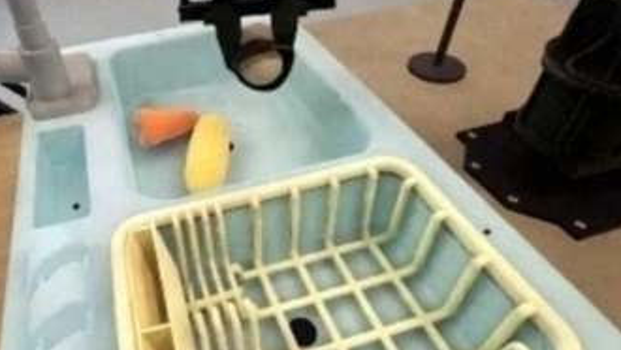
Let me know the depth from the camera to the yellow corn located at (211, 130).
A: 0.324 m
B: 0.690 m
A: 0.324 m
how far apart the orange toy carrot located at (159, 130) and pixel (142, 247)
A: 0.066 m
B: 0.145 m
B: 0.145 m
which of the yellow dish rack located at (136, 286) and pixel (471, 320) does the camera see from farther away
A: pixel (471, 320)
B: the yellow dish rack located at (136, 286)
A: pixel (471, 320)
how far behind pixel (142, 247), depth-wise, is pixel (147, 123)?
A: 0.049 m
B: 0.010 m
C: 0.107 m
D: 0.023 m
C: 0.107 m
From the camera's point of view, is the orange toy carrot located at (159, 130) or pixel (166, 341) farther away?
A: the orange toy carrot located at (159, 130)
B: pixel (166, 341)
A: the orange toy carrot located at (159, 130)
